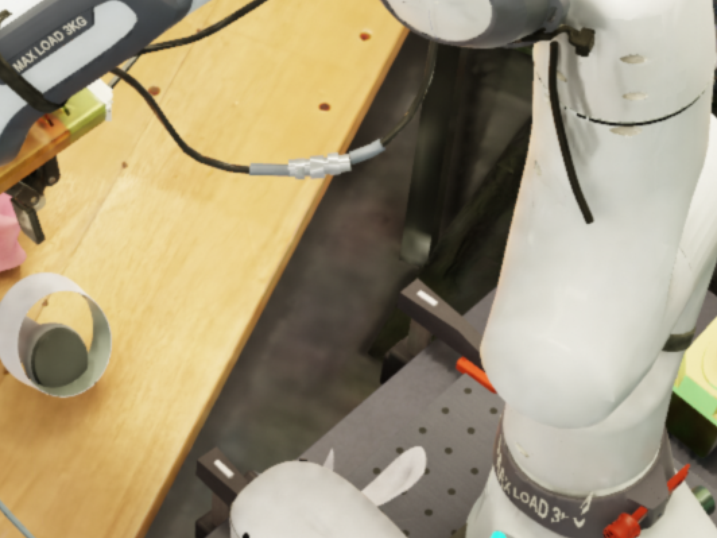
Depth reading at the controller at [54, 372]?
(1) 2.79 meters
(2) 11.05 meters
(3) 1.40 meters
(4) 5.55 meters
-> 1
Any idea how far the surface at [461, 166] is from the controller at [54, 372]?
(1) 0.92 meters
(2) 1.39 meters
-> 2
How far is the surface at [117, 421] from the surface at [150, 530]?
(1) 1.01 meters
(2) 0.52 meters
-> 1
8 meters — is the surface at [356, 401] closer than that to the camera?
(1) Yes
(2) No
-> 1
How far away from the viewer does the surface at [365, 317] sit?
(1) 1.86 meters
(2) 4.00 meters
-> 2
